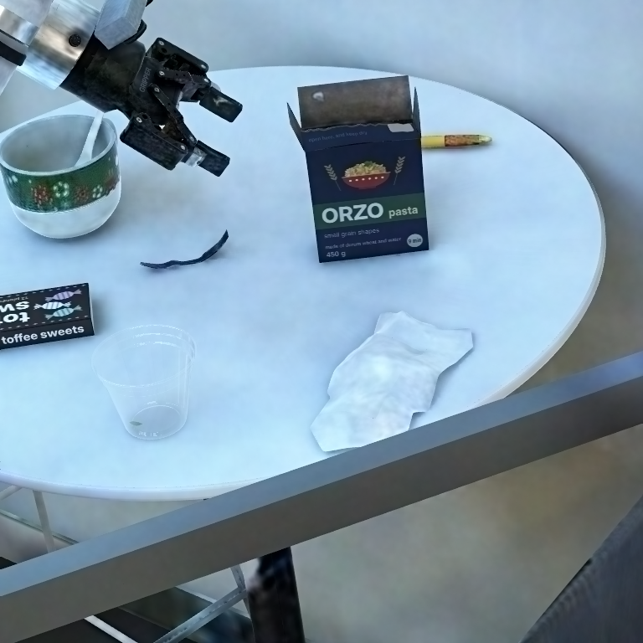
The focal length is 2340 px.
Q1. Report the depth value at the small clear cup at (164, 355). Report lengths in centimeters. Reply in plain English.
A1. About 210 centimeters from the camera.

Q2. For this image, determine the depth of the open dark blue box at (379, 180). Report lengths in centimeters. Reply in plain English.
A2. About 224 centimeters from the camera.

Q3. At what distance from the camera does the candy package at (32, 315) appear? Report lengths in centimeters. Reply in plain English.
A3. Depth: 223 centimeters.

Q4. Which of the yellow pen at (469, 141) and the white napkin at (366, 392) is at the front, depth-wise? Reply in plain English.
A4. The closer one is the white napkin.

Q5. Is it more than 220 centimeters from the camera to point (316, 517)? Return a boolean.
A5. false

